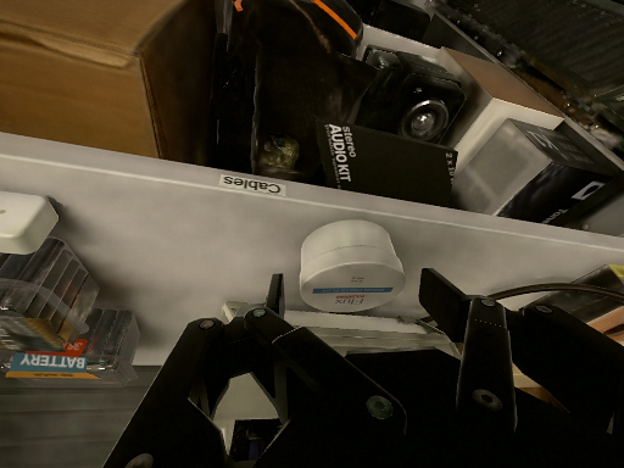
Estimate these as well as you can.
the white round container at 352,233 depth value: 156 millimetres
camera range to the surface at 276,279: 141 millimetres
camera-nearest of the surface at 616,421 and the surface at 178,48: the surface at 616,421
nearer of the surface at 209,67 and the surface at 235,435: the surface at 235,435
sensor-to-surface at 106,56 distance: 187 millimetres
range to the surface at 577,241: 203 millimetres
